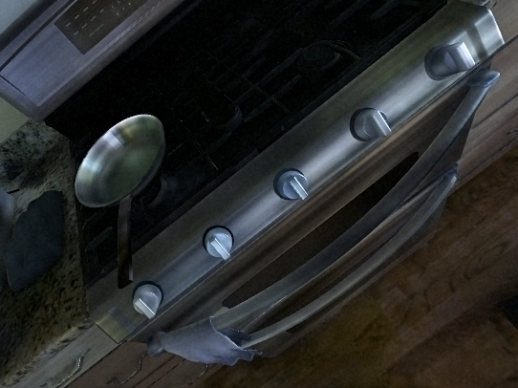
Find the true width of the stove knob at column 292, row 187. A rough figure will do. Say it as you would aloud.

Four centimetres.

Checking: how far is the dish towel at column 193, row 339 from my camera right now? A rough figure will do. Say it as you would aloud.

Forty-four centimetres.

